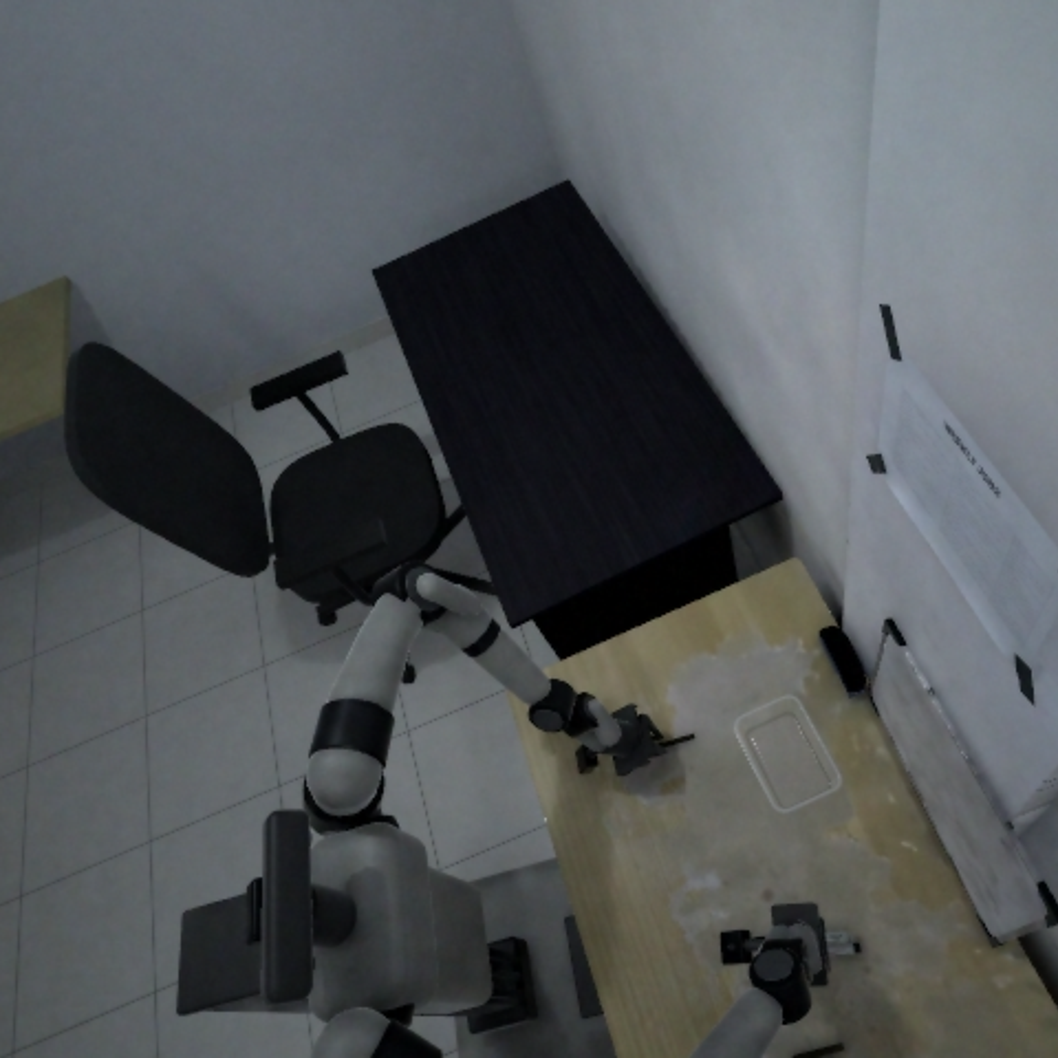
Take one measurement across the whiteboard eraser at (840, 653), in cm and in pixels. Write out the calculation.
Physical span ≈ 12.7 cm
Edges: (827, 626), (861, 693)
Span in the image = √((861 - 827)² + (693 - 626)²) = 75 px
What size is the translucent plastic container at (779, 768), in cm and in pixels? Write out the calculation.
Physical span ≈ 17.1 cm
Edges: (764, 705), (812, 802)
Span in the image = √((812 - 764)² + (802 - 705)²) = 108 px
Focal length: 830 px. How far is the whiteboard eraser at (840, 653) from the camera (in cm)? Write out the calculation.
Distance = focal length × physical span / span in the image = 830 × 12.7 / 75 = 140.5 cm
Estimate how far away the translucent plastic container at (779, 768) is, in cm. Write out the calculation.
Distance = focal length × physical span / span in the image = 830 × 17.1 / 108 = 131.4 cm
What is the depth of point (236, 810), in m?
2.363
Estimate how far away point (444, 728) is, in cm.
235.4
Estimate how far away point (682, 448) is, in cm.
174.9
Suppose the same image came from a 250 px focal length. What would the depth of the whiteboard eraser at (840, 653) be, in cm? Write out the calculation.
Distance = focal length × physical span / span in the image = 250 × 12.7 / 75 = 42.3 cm
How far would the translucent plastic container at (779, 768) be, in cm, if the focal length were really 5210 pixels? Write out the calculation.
Distance = focal length × physical span / span in the image = 5210 × 17.1 / 108 = 824.9 cm
